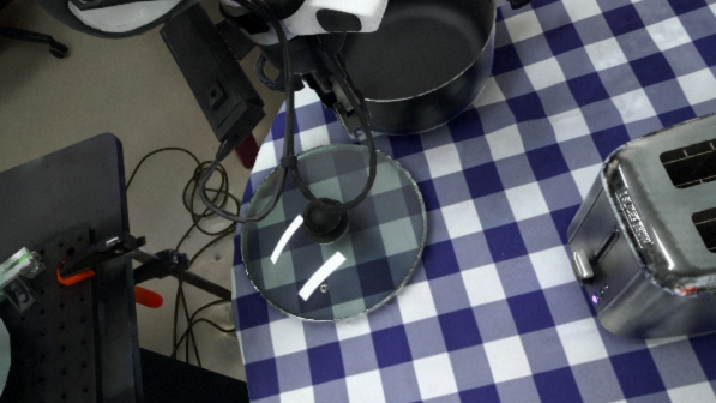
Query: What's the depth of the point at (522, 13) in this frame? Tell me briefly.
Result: Roughly 82.0 centimetres from the viewpoint.
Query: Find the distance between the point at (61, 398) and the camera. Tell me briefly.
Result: 59.0 centimetres, roughly.
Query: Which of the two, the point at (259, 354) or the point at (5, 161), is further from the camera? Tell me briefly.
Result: The point at (5, 161) is deeper.
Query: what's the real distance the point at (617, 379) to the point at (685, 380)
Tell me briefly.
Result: It comes to 6.3 centimetres.
